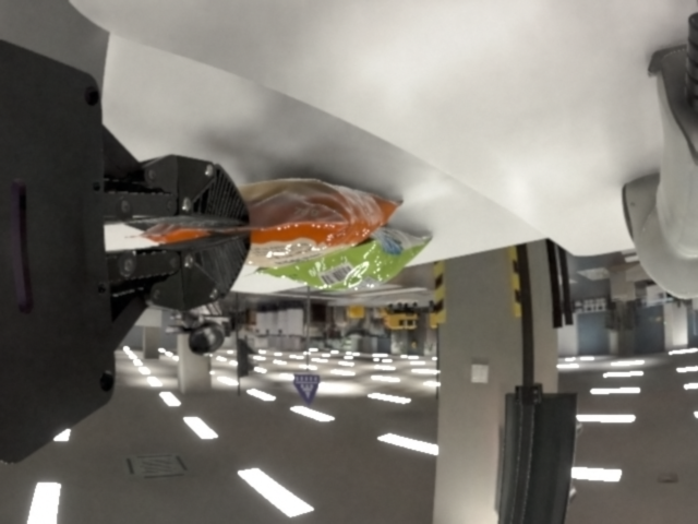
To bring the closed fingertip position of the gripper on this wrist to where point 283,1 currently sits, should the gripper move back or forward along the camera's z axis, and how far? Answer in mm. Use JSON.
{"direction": "back", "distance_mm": 111}

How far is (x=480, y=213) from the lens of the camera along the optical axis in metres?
0.40

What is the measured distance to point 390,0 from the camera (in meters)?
0.08

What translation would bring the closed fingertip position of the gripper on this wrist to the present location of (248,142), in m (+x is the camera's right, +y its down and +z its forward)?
(-0.006, -0.071, 0.049)

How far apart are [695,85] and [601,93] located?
57 mm

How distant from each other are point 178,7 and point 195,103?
0.398 feet

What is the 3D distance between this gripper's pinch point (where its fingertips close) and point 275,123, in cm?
8.2

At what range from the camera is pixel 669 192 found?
103 millimetres

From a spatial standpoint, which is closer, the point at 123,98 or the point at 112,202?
the point at 112,202

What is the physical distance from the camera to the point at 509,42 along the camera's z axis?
0.302 feet

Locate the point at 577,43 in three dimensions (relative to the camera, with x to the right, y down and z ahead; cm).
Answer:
(8.0, -7.6, 8.5)

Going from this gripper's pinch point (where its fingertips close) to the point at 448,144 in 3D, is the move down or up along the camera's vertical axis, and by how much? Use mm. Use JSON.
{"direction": "up", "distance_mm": 42}

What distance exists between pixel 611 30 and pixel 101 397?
0.613ft

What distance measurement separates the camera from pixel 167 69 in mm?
152

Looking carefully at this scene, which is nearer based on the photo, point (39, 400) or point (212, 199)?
point (39, 400)

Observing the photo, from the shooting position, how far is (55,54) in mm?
728

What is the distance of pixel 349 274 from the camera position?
1.165 ft

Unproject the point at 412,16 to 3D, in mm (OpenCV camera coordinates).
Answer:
(20, -76, 87)

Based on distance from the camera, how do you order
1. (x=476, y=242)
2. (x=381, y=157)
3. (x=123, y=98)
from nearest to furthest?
1. (x=123, y=98)
2. (x=381, y=157)
3. (x=476, y=242)

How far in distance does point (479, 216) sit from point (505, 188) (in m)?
0.20

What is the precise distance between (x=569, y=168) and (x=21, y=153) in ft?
0.81

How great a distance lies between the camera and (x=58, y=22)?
609 millimetres

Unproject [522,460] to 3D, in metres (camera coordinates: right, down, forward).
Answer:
(0.712, 0.810, 1.127)

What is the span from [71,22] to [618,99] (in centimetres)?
129.3

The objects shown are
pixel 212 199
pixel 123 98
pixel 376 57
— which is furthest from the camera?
pixel 123 98

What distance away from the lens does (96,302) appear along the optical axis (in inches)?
2.63

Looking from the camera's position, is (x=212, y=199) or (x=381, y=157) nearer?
(x=212, y=199)
